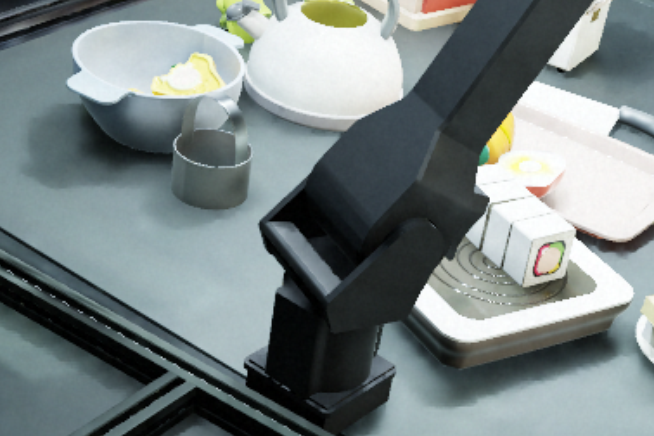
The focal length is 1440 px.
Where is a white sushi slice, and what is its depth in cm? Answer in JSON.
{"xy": [511, 213], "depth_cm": 92.1}
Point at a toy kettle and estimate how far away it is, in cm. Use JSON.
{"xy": [300, 83], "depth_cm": 108.9}
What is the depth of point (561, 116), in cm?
120.9
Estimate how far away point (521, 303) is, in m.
0.909
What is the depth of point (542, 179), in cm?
106.1
